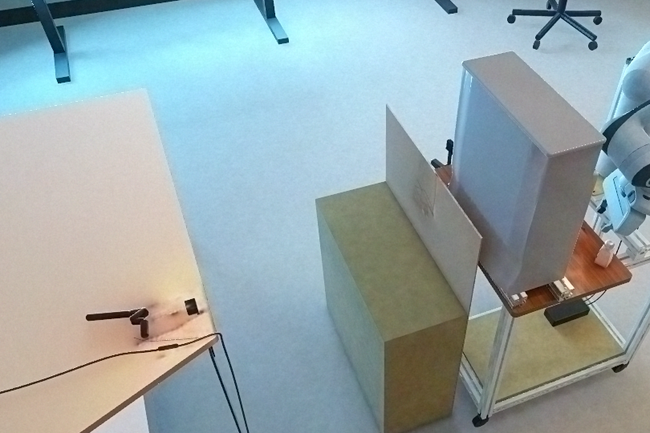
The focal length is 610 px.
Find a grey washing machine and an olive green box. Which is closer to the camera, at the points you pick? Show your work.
Grey washing machine: at (540, 196), depth ≈ 129.3 cm
Olive green box: at (412, 289), depth ≈ 179.2 cm
Comparison: 129.3 < 179.2
Closer: grey washing machine
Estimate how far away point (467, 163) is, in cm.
155.0
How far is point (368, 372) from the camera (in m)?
2.014
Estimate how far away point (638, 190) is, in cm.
147.9
